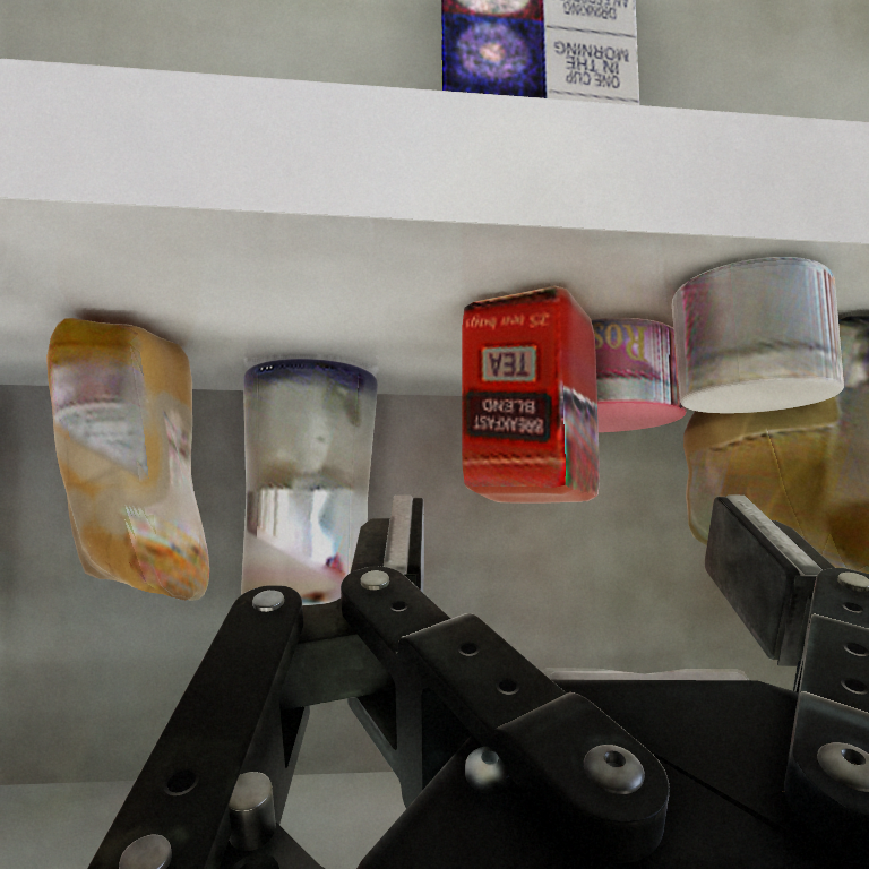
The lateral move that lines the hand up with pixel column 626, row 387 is 0.036 meters right.
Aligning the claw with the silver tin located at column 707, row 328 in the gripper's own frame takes 0.050 meters right and 0.043 meters up.
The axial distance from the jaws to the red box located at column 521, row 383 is 0.050 meters.
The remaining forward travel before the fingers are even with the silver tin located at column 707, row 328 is 0.044 meters.
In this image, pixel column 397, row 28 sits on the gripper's left.
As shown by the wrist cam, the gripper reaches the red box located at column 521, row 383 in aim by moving up.
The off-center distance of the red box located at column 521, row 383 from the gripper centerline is 0.006 meters left.
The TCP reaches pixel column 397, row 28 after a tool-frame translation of 0.060 meters left, 0.188 meters up and 0.317 meters forward.
